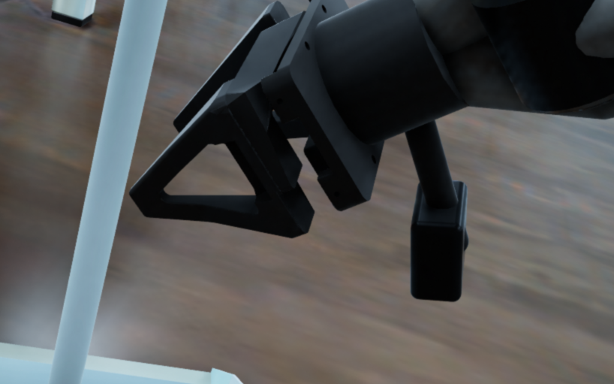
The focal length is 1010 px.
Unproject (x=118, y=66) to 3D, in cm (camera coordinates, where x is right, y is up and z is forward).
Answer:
(-8.0, 5.3, 42.3)

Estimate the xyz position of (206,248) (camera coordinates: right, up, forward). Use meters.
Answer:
(-0.099, -0.056, 0.996)

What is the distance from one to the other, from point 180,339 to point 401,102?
0.497 m

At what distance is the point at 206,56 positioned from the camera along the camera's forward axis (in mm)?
1521

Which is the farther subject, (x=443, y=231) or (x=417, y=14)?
(x=443, y=231)

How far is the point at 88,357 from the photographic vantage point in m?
0.785

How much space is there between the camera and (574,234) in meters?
1.280

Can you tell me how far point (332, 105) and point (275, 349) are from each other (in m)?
0.499

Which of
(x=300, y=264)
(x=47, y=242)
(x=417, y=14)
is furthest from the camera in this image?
(x=300, y=264)

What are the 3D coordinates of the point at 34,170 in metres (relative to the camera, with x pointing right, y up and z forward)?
(-0.286, 0.023, 1.047)

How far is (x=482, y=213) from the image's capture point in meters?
1.261

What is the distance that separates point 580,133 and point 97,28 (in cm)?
80.0

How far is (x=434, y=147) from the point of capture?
432 millimetres

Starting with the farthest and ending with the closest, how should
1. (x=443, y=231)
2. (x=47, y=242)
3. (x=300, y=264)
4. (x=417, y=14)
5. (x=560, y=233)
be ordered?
(x=560, y=233)
(x=300, y=264)
(x=47, y=242)
(x=443, y=231)
(x=417, y=14)

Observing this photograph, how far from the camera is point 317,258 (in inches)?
40.89

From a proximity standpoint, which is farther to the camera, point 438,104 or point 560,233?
point 560,233

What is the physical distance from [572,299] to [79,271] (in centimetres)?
74.9

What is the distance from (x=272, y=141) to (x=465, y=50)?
0.083m

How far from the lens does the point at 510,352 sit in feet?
3.190

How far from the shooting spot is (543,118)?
169.4 cm

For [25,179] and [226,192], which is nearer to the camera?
[25,179]

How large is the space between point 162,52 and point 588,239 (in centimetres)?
66.3

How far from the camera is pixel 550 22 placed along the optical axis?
1.111ft
